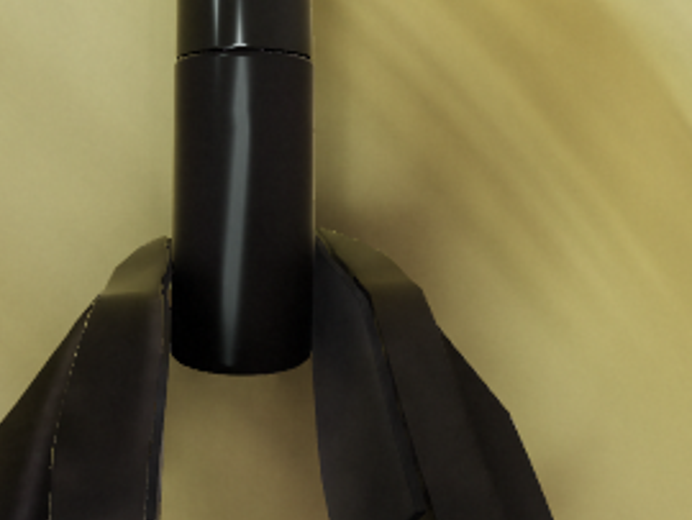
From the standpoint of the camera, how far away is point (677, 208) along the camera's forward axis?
13.1 cm

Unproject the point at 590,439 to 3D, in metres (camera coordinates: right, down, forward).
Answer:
(0.054, 0.040, 0.128)

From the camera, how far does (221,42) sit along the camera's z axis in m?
0.067

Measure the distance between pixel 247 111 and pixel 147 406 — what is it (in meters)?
0.036

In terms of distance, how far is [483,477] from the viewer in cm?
4.7

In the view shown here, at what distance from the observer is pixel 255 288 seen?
0.235 ft

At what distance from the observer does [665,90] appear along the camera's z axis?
0.422ft

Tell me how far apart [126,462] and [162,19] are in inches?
3.21

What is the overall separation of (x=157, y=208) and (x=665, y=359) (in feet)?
0.376

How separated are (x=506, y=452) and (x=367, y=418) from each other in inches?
0.55

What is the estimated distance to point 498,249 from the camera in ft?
0.388

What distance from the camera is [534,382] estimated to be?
123mm

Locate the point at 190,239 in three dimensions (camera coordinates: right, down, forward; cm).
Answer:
(-1.8, -0.2, 7.2)

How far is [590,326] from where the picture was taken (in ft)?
0.412

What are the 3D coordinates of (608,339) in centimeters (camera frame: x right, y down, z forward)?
(5.6, 1.8, 12.7)

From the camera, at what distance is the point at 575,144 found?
4.81 inches
